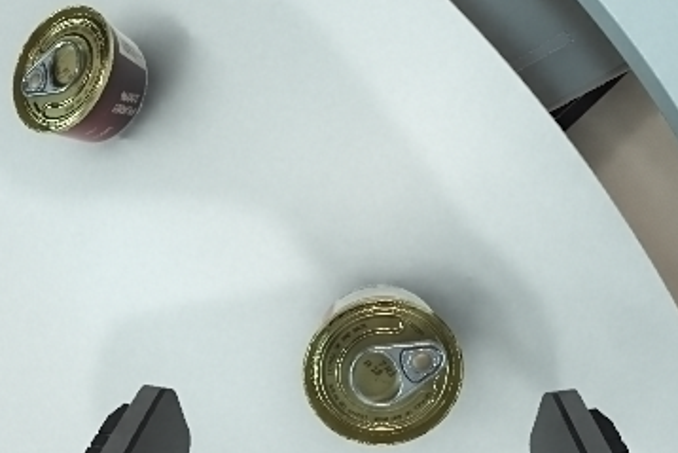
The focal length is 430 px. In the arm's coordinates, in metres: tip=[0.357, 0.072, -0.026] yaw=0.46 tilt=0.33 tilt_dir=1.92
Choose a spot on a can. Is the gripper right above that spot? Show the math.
Can: pixel (67, 86)
Spot straight below the gripper: (357, 360)
Offset right in the image ≈ -0.110 m
Offset up in the image ≈ 0.095 m
Image right, in the arm's axes = (cos(yaw), sin(yaw)) = (cos(0.46), sin(0.46)) = (0.896, 0.444)
Image up, in the arm's axes = (-sin(yaw), cos(yaw)) = (-0.444, 0.896)
Move = offset right × image right + offset up × image up = -0.110 × (0.896, 0.444) + 0.095 × (-0.444, 0.896) = (-0.141, 0.036) m
New position = tip + move = (0.357, 0.072) + (-0.141, 0.036) = (0.216, 0.108) m
Length of the move = √((-0.141)² + 0.036²) = 0.146 m
Lined up (within 0.02 m)? 0.146 ≥ 0.02, so no
